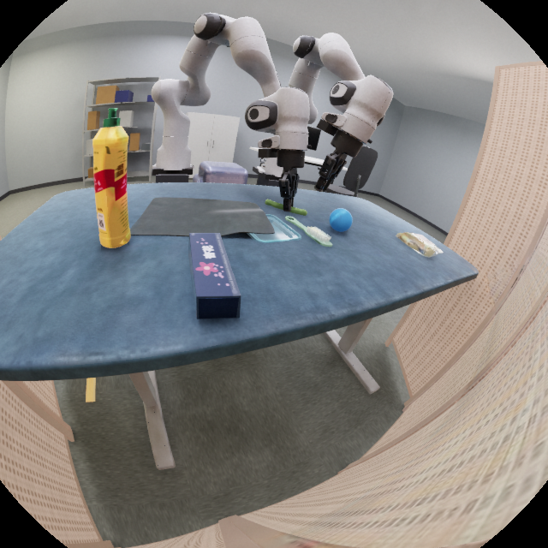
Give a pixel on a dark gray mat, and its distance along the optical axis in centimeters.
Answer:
[218, 221], 48.7 centimeters

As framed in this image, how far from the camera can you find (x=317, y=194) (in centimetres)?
94.6

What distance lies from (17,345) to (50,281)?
125 millimetres

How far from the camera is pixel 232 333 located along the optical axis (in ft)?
0.843

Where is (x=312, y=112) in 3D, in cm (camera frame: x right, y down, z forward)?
(17.3, -73.4, 89.2)

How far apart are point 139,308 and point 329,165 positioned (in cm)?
49.8

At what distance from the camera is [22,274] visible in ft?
0.749

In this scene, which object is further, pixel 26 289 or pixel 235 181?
pixel 235 181

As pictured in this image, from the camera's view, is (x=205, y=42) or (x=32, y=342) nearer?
(x=32, y=342)

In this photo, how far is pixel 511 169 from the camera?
0.510 m

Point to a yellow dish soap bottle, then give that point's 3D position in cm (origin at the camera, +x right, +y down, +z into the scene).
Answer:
[113,227], at (-26.5, -7.7, 32.3)

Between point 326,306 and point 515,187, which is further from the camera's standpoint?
point 515,187

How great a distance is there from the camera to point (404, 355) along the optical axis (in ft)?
3.642

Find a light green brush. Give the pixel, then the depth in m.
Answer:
[312, 230], 0.526 m

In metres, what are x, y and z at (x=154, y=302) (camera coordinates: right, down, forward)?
(-0.149, 0.036, 0.268)

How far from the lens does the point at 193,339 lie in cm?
23.7

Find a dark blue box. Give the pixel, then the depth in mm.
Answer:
(215, 272), 286 mm

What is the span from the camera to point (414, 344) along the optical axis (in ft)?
3.436

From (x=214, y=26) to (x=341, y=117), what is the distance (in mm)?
491

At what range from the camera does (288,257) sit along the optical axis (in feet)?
1.415

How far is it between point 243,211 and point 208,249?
0.864 feet
